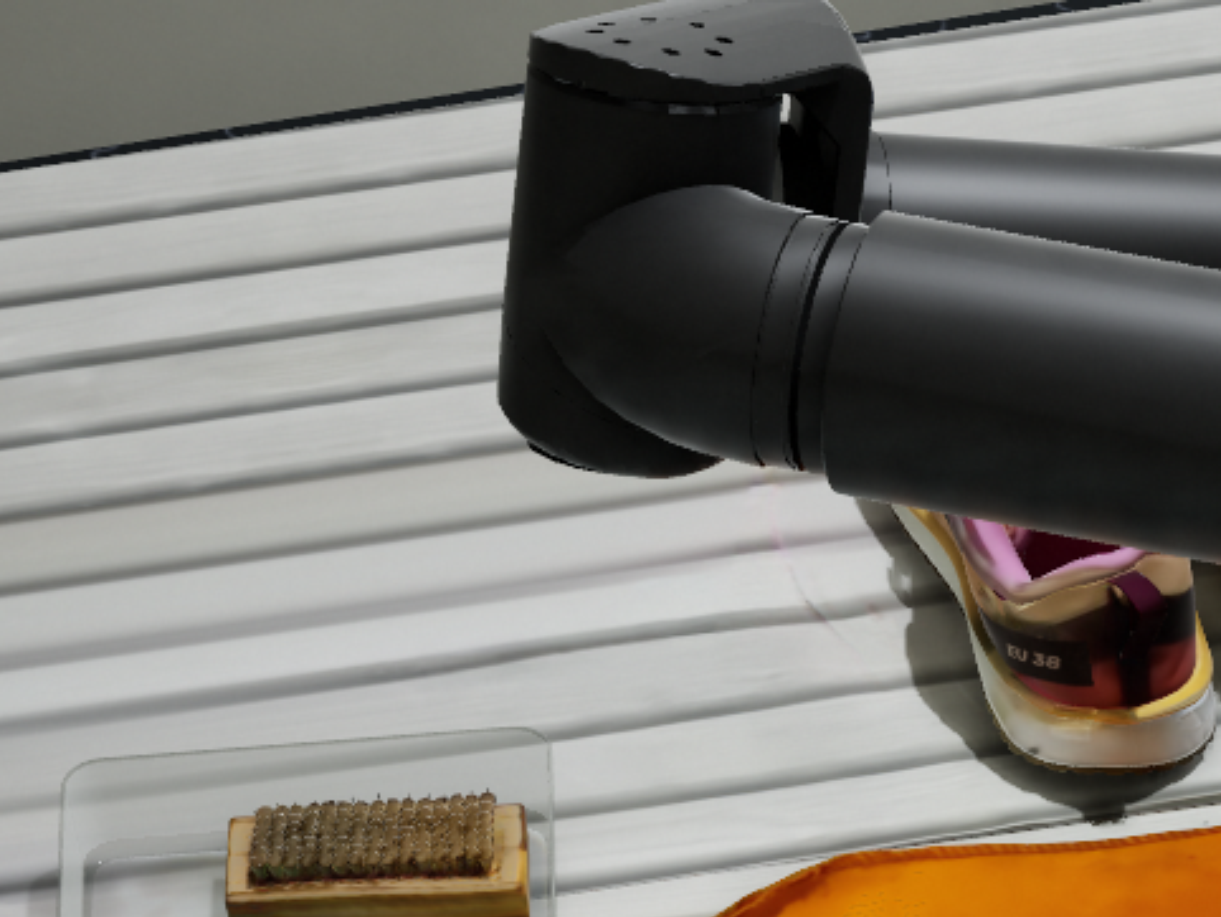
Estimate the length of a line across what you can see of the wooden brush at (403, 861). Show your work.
True size ≈ 10.8 cm
Edges: (225, 871), (529, 855)
Size in pixels = √((529 - 225)² + (871 - 855)²) = 304 px
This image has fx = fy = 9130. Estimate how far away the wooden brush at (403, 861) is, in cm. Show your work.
Distance = focal length × true size / size in pixels = 9130 × 10.8 / 304 = 324.4 cm
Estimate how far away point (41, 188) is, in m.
3.585
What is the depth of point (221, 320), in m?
3.522
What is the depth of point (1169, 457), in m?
2.628
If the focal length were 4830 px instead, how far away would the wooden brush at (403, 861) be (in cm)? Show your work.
Distance = focal length × true size / size in pixels = 4830 × 10.8 / 304 = 171.6 cm
